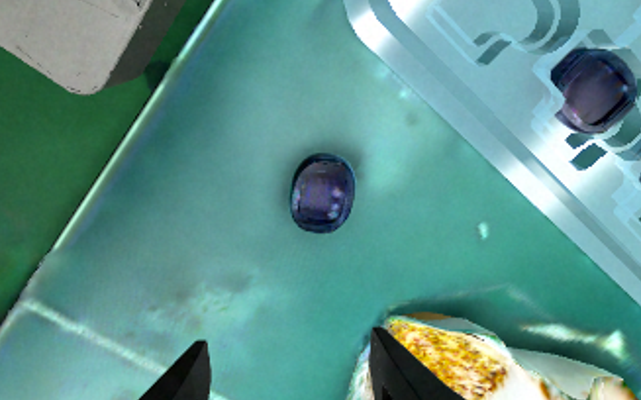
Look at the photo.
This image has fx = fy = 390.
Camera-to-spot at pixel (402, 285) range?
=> 172 millimeters.
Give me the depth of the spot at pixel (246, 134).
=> 140 millimeters.
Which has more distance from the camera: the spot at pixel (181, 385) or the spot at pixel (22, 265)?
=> The spot at pixel (22, 265).
